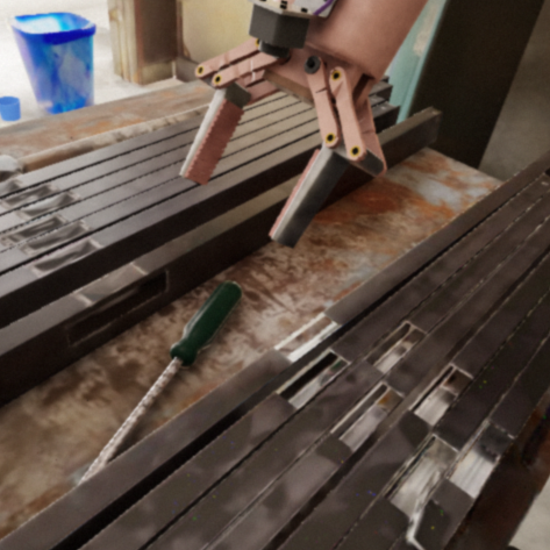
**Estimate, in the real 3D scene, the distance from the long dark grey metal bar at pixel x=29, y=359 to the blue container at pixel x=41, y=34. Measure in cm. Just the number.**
201.4

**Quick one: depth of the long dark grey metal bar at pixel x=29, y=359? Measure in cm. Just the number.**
33.6

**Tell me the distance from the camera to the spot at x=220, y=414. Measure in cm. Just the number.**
30.2

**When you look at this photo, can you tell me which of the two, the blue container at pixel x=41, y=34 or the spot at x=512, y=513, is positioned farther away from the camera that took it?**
blue container at pixel x=41, y=34

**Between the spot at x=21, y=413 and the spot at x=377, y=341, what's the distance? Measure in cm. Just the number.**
22.3

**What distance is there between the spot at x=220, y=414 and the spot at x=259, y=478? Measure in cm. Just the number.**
4.3

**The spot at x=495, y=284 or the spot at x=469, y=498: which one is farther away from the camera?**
spot at x=495, y=284

